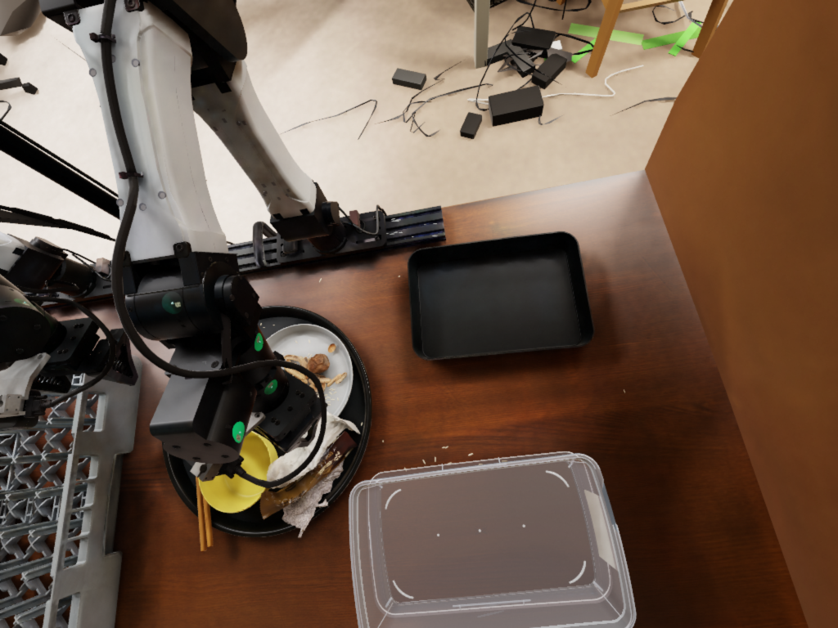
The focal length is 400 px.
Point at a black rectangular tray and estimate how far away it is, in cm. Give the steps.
Location: (506, 277)
Endpoints: (410, 303), (586, 287)
Size in pixels = sqrt((586 - 410)^2 + (303 - 287)^2) = 177 px
Actual size ≈ 27.5 cm
Distance from the camera = focal length * actual size / size in pixels = 400 * 27.5 / 177 = 62.1 cm
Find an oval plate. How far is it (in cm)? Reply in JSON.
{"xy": [341, 363], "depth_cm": 65.8}
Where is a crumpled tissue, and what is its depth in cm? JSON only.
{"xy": [295, 513], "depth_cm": 58.9}
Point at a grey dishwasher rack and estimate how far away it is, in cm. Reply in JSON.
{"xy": [89, 571], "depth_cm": 58.7}
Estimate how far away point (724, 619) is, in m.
0.497
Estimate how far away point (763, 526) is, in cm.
51.6
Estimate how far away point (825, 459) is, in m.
0.397
